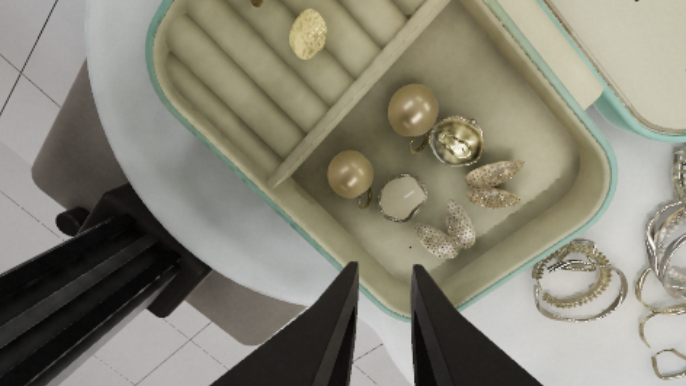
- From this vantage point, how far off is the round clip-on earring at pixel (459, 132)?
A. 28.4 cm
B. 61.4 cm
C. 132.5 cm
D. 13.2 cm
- D
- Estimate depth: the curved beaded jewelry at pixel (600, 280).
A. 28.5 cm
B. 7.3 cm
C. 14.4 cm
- C
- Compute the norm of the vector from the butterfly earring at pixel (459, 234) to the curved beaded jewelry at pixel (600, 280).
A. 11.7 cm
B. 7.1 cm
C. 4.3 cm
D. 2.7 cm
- B
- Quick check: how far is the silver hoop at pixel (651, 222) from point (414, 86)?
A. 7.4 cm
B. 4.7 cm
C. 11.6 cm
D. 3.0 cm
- C
